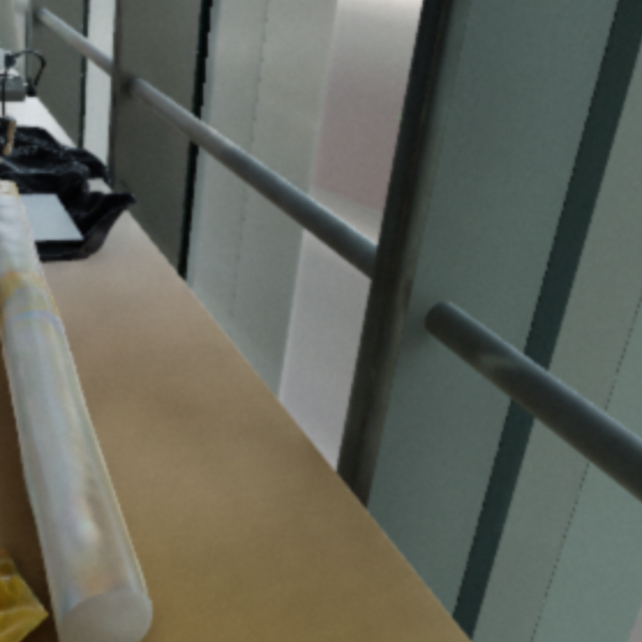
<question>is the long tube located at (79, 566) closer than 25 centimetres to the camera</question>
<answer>no</answer>
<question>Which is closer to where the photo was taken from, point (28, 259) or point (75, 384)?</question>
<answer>point (75, 384)</answer>
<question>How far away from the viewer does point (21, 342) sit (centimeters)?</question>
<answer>81.1 centimetres</answer>
